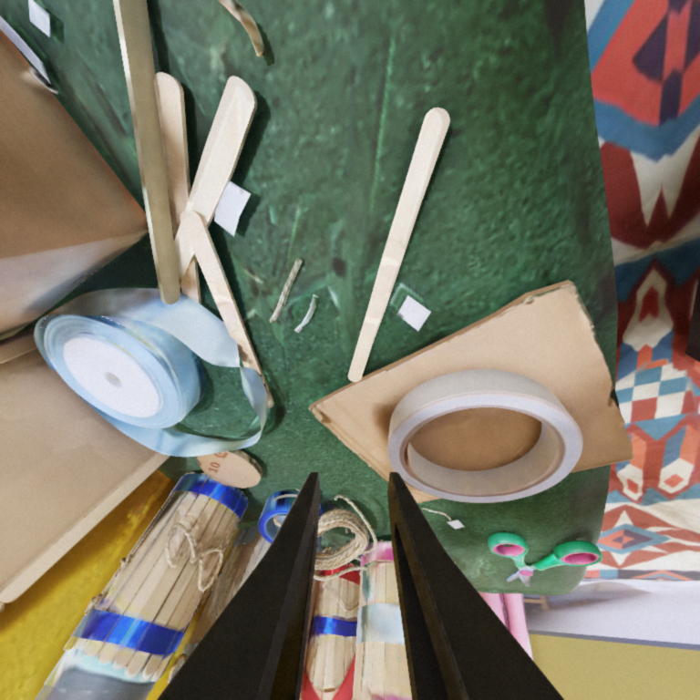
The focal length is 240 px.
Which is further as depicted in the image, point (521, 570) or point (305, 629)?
point (521, 570)

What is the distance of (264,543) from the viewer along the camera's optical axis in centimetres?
26.5

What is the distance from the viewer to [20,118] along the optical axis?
0.084m

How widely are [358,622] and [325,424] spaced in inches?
8.17

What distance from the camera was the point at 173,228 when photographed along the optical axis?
11.3 centimetres

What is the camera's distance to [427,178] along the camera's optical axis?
0.089 meters

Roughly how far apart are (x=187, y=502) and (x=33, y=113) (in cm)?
26.0

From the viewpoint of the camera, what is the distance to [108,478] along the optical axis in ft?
0.598

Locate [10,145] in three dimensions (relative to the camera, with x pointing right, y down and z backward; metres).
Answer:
(-0.111, -0.067, -0.080)

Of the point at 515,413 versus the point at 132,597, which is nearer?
the point at 515,413

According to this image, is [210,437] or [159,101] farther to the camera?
[210,437]

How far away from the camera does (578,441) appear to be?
0.119 meters

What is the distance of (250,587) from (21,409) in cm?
21.3

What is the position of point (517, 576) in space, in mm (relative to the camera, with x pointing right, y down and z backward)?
(179, 242, -261)

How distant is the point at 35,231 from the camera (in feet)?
0.259

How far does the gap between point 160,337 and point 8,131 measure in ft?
0.290

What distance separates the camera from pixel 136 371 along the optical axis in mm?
142
